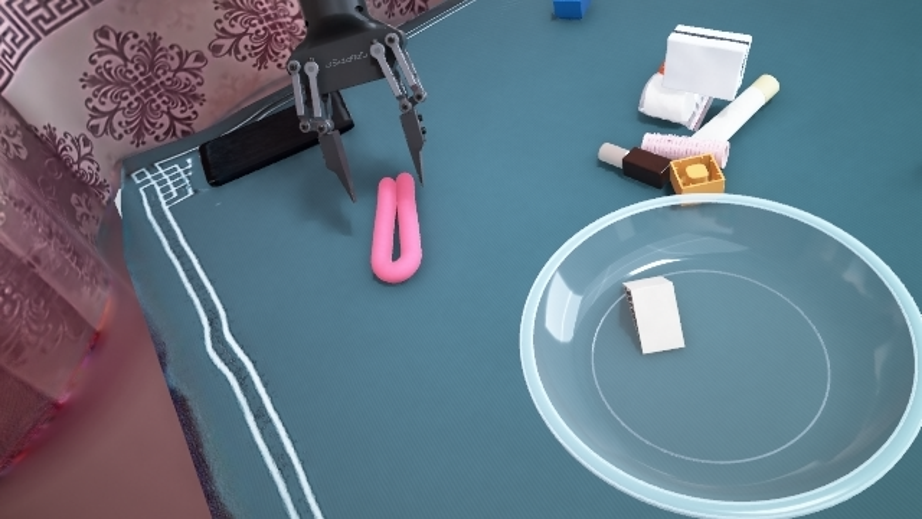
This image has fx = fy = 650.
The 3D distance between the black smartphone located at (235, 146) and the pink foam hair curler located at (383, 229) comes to 9.9 inches.
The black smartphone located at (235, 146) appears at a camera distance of 27.3 inches.
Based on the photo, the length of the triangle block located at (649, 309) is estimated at 2.0 inches.
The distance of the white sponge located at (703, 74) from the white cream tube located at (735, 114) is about 1.8 inches.
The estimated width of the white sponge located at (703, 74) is 2.4 inches.
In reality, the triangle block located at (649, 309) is 1.2 inches wide.
